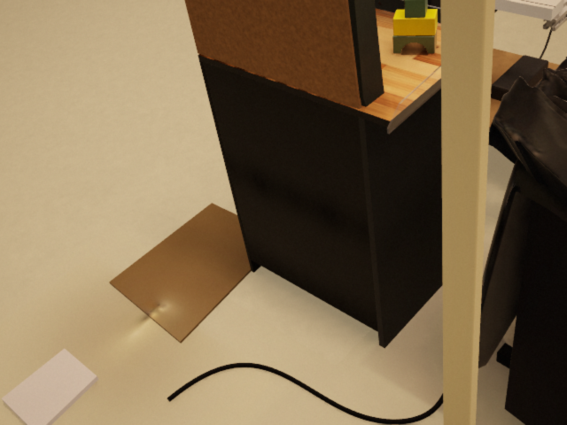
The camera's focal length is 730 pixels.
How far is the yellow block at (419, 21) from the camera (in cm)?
102.9
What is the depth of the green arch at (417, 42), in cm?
106.2
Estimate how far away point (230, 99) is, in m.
1.235
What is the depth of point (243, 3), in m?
1.063
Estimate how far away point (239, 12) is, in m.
1.081
